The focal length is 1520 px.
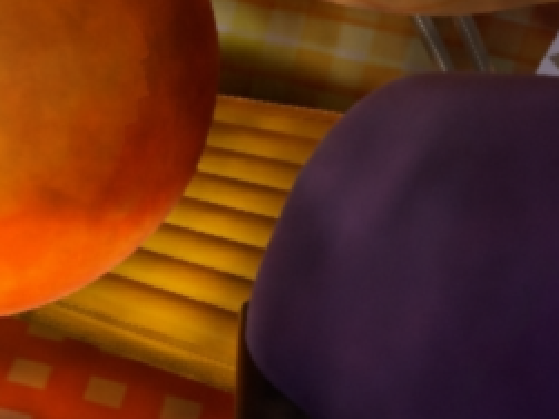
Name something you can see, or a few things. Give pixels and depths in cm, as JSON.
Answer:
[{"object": "round orange toy", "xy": [36, 81], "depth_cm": 16.1}]

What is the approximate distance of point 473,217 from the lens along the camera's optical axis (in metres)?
0.136

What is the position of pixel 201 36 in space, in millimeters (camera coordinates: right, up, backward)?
(-9, 20, -178)

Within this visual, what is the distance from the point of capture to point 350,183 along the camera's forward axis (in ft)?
0.481

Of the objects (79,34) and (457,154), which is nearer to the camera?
(457,154)

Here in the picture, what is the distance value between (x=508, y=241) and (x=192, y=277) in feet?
0.253

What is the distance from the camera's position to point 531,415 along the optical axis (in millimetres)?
128

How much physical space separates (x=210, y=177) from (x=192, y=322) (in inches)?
0.81

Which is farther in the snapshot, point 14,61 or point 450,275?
point 14,61

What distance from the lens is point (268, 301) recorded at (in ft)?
0.488

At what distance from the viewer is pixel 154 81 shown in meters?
0.169

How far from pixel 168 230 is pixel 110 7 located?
0.049 m

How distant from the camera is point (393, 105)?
15.0cm

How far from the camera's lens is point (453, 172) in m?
0.139

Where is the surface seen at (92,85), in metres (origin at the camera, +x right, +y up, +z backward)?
(-0.020, 0.013, -0.164)

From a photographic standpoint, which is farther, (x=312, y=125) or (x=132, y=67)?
(x=312, y=125)

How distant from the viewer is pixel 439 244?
0.136 meters
